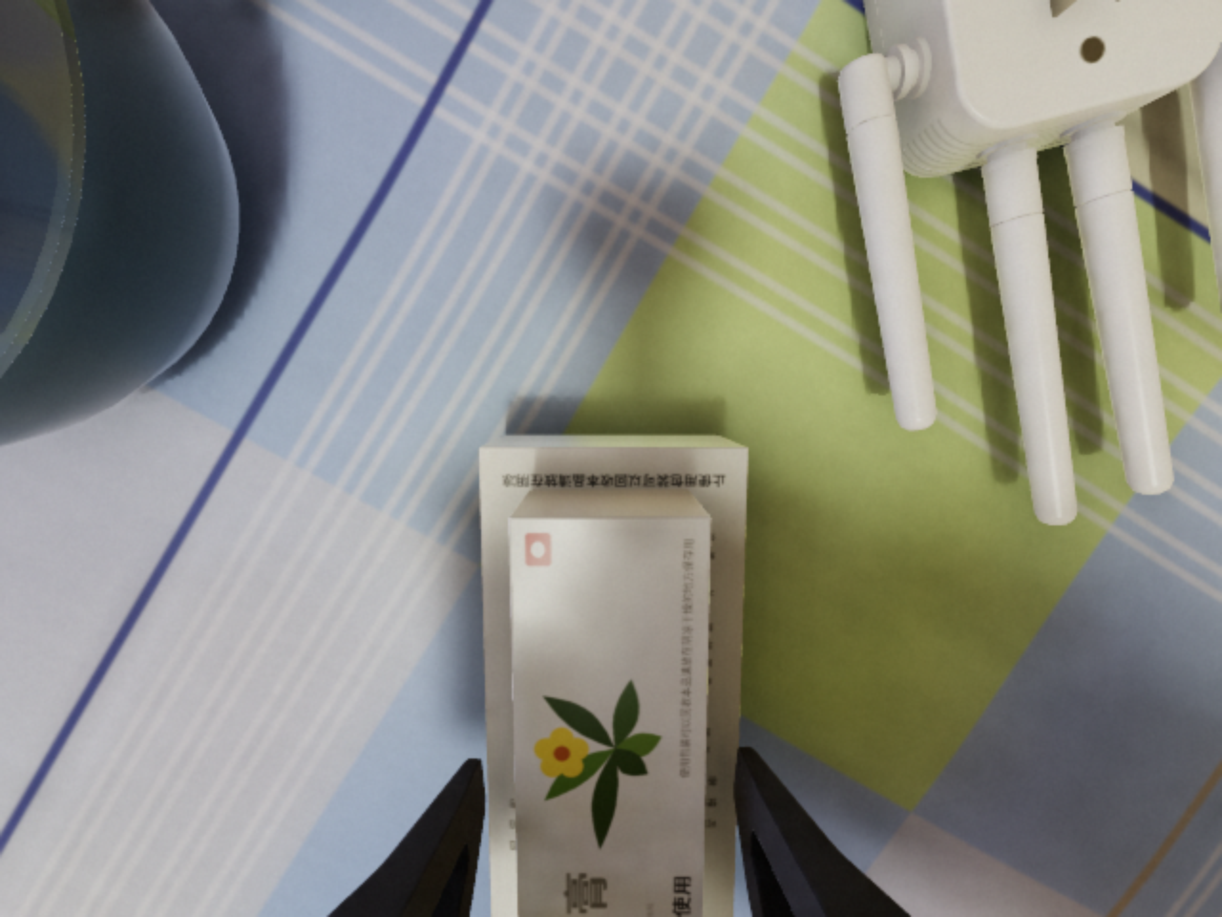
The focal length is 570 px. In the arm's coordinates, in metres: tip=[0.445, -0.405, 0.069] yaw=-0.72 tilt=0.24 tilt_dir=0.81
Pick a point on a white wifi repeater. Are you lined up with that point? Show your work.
White wifi repeater: at (988, 102)
Where the gripper would land: (609, 739)
Error right in the image: about 0.079 m
Error up in the image: about 0.141 m
Image right, in the arm's axes = (cos(yaw), sin(yaw)) = (cos(-0.72), sin(-0.72)) = (0.752, -0.659)
Image up, in the arm's axes = (-sin(yaw), cos(yaw)) = (0.659, 0.752)
Move = error right * image right + error up * image up = 0.079 * (0.752, -0.659) + 0.141 * (0.659, 0.752) = (0.152, 0.054) m
Target = tip + move = (0.445, -0.405) + (0.152, 0.054) = (0.597, -0.351) m
Distance to move = sqrt(0.152^2 + 0.054^2) = 0.161 m
Lined up (within 0.02 m)? 0.161 >= 0.02, so no
